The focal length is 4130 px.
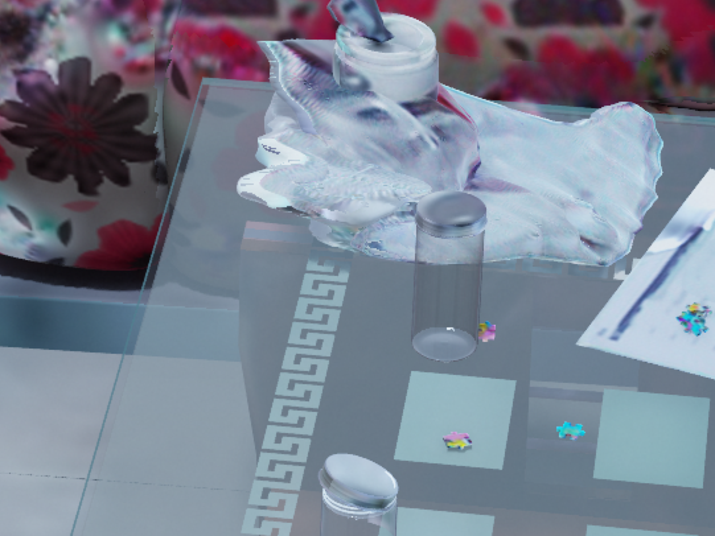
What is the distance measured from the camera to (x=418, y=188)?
10.258 ft

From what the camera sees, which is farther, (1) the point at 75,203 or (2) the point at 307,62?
(1) the point at 75,203

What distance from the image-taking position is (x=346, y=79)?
3.238 m

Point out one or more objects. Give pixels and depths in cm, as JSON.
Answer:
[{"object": "crumpled plastic bag", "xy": [422, 136], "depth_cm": 320.6}, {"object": "clear jar", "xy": [448, 329], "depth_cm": 309.8}]

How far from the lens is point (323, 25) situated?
370.7 cm

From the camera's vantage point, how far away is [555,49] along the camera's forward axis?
369.8 centimetres

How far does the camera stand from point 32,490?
3712mm

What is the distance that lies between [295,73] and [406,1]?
0.450m

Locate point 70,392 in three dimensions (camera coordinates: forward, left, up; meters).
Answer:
(3.853, 0.267, -0.116)

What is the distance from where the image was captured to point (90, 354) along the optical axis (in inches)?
154.00

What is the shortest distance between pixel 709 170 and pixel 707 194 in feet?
0.125

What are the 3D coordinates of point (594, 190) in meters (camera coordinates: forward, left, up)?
(3.304, -0.189, 0.062)

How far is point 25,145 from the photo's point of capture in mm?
3761

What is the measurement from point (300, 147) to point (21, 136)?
579mm

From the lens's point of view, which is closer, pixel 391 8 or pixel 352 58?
pixel 352 58

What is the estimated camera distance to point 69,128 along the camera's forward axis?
146.99 inches

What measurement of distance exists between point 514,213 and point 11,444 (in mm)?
728
